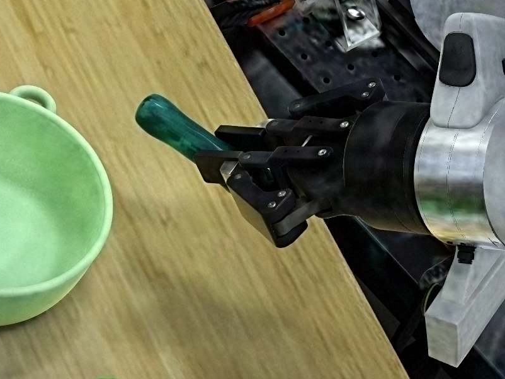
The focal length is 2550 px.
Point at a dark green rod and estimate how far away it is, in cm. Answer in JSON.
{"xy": [165, 121], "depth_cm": 156.0}
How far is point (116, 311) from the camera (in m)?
1.587
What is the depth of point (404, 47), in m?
1.868
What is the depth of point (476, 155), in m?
1.389
